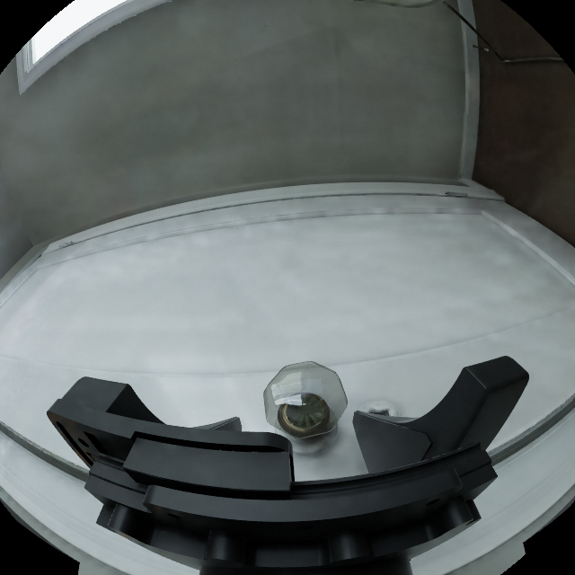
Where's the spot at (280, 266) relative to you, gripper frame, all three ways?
The move is 1.5 cm to the left, 2.2 cm up and 30.5 cm forward.
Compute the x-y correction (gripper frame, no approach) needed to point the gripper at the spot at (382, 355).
The alignment correction needed for the spot at (382, 355) in the gripper's own frame is 9.8 cm to the right and 2.3 cm down.
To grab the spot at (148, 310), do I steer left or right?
Left!
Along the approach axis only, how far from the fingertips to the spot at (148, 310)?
About 21.8 cm.
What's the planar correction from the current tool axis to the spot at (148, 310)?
In gripper coordinates, pointing the fingers straight at the spot at (148, 310) calls for a shift of 23.0 cm to the left and 2.5 cm down.
